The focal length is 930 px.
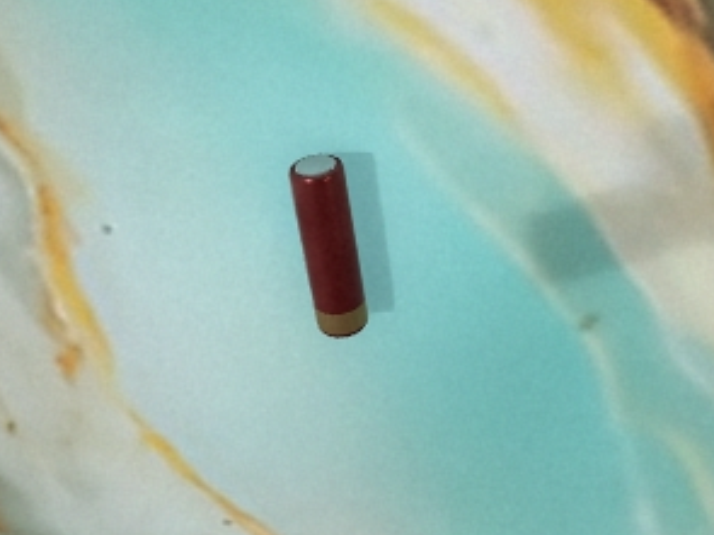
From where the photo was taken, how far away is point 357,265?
240 millimetres

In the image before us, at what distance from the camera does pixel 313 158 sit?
0.229 metres

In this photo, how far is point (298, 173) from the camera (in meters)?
0.225

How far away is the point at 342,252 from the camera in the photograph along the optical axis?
9.22 inches

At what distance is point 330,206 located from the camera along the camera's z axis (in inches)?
8.90

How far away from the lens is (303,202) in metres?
0.226
